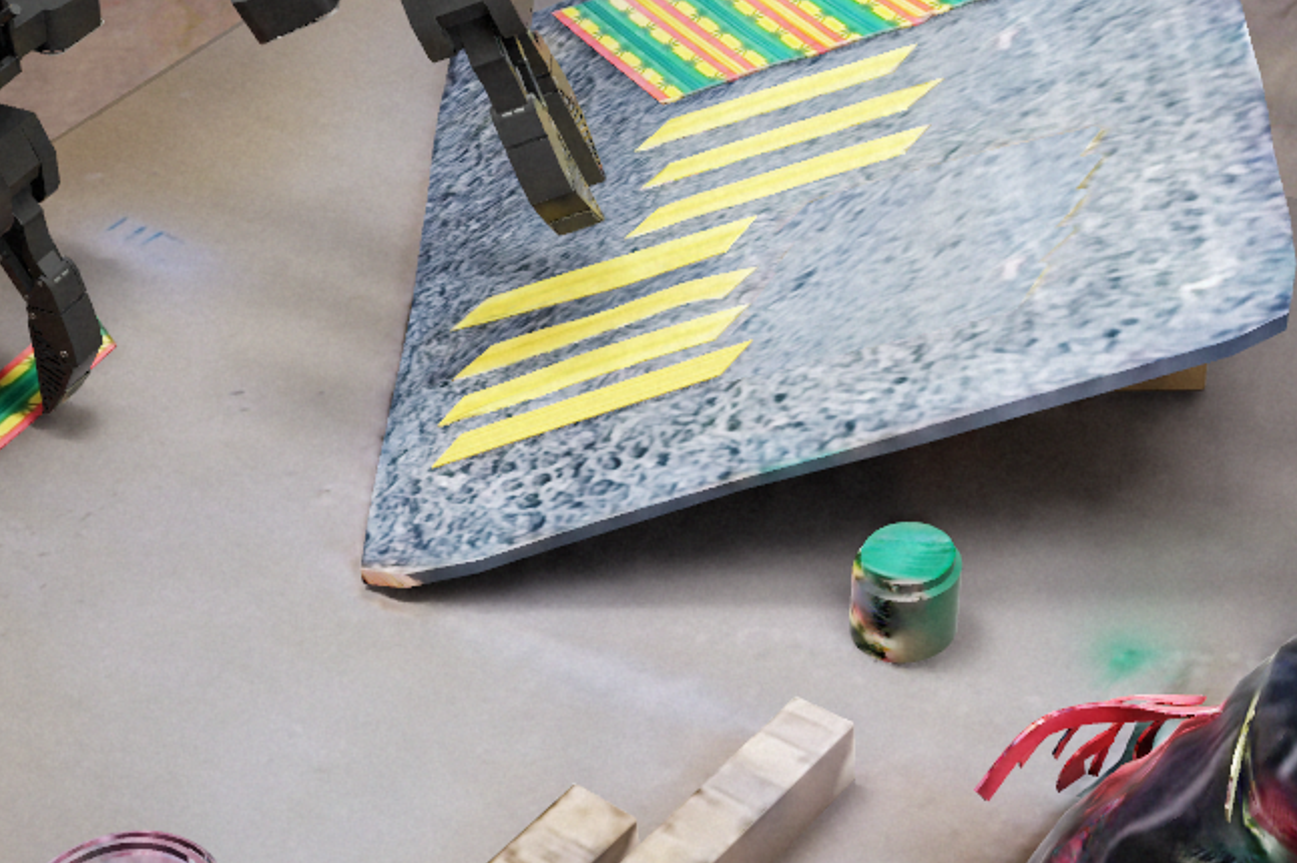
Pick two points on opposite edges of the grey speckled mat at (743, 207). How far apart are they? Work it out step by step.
Physical size ≈ 52.7 cm
Edges: (411, 303), (1256, 60)
Size in pixels = √((1256 - 411)² + (303 - 60)²) = 879 px
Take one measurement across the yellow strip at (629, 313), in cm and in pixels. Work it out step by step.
Physical size ≈ 17.0 cm
Edges: (470, 364), (748, 275)
Size in pixels = √((748 - 470)² + (364 - 275)²) = 292 px
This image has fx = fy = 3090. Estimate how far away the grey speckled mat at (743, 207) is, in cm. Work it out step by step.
Distance from the camera = focal length × physical size / size in pixels = 3090 × 52.7 / 879 = 185.3 cm
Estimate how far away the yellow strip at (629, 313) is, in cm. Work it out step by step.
Distance from the camera = focal length × physical size / size in pixels = 3090 × 17.0 / 292 = 179.9 cm
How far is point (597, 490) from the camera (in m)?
1.65
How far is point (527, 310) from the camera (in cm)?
180.5
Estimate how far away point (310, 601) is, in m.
1.66
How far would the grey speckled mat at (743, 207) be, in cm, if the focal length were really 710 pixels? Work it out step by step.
Distance from the camera = focal length × physical size / size in pixels = 710 × 52.7 / 879 = 42.6 cm
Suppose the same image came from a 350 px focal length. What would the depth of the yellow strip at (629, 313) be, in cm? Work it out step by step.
Distance from the camera = focal length × physical size / size in pixels = 350 × 17.0 / 292 = 20.4 cm
